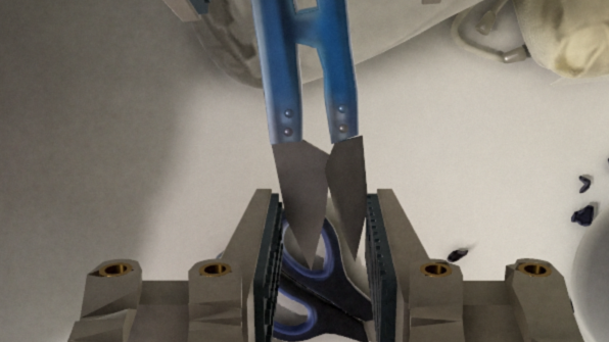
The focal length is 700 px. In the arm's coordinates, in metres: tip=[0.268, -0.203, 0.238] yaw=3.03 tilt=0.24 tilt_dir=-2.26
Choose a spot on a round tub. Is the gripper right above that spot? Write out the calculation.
Round tub: at (602, 305)
Going straight down, the gripper lands at: (271, 158)
Gap right in the picture ≈ 0.187 m
Gap up in the picture ≈ -0.082 m
Picture right, in the arm's axes = (cos(yaw), sin(yaw)) = (cos(3.03), sin(3.03)) = (-0.994, 0.111)
Picture up, in the arm's axes = (-sin(yaw), cos(yaw)) = (-0.111, -0.994)
Move = gap right · picture right + gap up · picture up = 0.187 · (-0.994, 0.111) + (-0.082) · (-0.111, -0.994) = (-0.177, 0.102) m
Goal = tip + move = (0.268, -0.203) + (-0.177, 0.102) = (0.091, -0.101) m
Length of the move = √((-0.177)² + 0.102²) = 0.204 m
Lined up (within 0.02 m)? 0.204 ≥ 0.02, so no
